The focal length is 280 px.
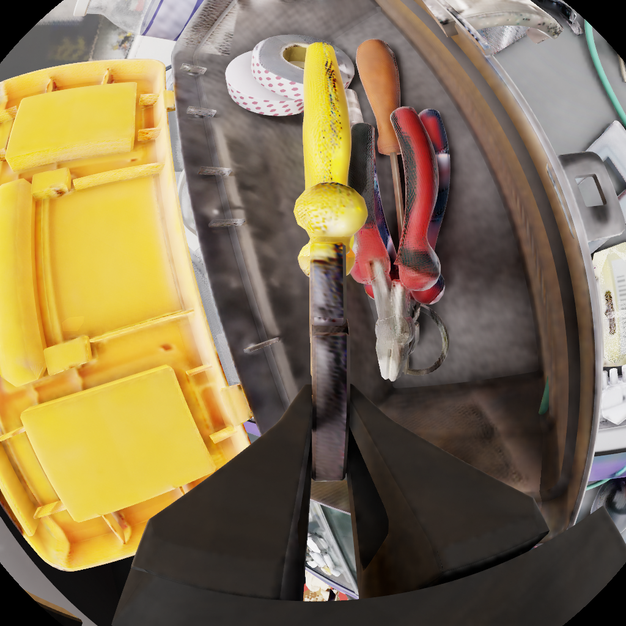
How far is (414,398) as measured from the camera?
0.182m

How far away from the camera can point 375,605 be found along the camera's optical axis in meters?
0.016

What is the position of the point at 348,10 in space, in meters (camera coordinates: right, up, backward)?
(0.029, 0.243, -0.123)

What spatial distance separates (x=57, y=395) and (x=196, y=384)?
0.088 m

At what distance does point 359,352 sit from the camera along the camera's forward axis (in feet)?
0.631

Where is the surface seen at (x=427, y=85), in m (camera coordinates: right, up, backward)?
(0.077, 0.153, -0.130)

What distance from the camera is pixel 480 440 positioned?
112mm

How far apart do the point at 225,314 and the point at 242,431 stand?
6.6 centimetres

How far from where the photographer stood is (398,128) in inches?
5.07

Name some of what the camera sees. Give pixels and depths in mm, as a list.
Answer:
- orange handled screwdriver [386, 79]: 131 mm
- white tape roll [247, 98]: 149 mm
- thin metal ring [445, 348]: 167 mm

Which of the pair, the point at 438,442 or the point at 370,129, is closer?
the point at 438,442

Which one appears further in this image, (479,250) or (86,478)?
(479,250)

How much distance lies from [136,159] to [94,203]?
4.5 cm

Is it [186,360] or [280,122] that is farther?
[280,122]

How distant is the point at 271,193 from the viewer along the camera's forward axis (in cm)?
16.9

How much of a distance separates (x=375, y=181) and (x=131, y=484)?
235 millimetres

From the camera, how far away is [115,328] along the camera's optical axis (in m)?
0.128

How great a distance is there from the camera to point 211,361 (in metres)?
0.146
